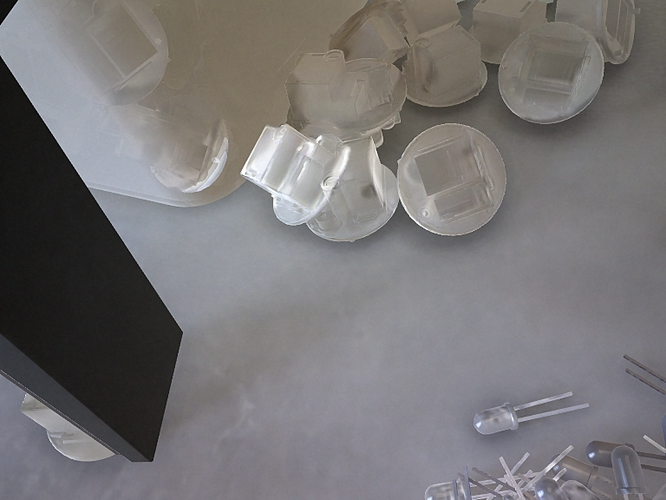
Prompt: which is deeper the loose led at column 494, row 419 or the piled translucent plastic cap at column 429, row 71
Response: piled translucent plastic cap

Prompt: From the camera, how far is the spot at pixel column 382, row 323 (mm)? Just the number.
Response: 147

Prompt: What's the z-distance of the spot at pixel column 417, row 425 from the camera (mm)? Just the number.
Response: 129

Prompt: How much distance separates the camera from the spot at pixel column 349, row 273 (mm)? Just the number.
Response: 159

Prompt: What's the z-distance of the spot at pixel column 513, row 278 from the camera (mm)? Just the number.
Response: 148

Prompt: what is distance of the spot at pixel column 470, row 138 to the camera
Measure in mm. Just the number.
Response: 152

